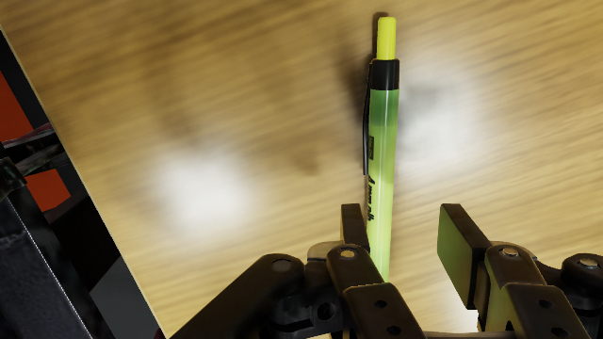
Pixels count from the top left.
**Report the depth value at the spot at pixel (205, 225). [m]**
0.236 meters

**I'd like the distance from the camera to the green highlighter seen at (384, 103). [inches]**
7.8 inches

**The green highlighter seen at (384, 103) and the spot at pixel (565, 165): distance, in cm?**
9.9 centimeters

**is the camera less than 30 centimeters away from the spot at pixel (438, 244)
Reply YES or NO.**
YES

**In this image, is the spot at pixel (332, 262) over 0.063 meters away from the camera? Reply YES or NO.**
YES

